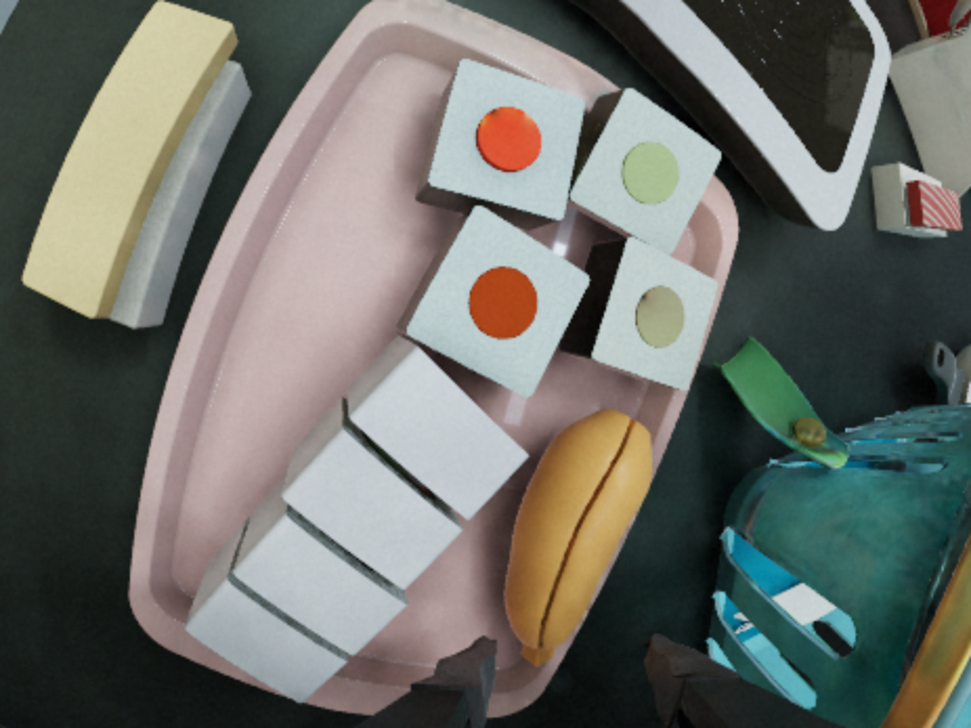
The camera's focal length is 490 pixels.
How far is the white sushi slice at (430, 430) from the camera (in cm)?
10.7
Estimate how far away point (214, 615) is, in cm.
8.5
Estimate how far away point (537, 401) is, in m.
0.153
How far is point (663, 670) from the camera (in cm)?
10.3
